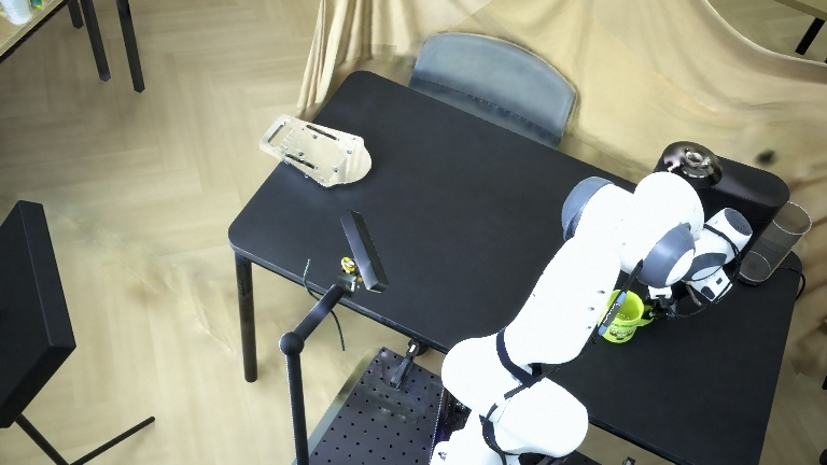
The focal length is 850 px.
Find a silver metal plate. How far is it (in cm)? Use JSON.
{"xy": [333, 168], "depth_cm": 214.4}
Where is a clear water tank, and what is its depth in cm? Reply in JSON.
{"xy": [764, 263], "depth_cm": 201.9}
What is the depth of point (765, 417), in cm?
189.5
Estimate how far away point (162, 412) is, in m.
2.50
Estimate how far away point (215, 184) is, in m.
3.02
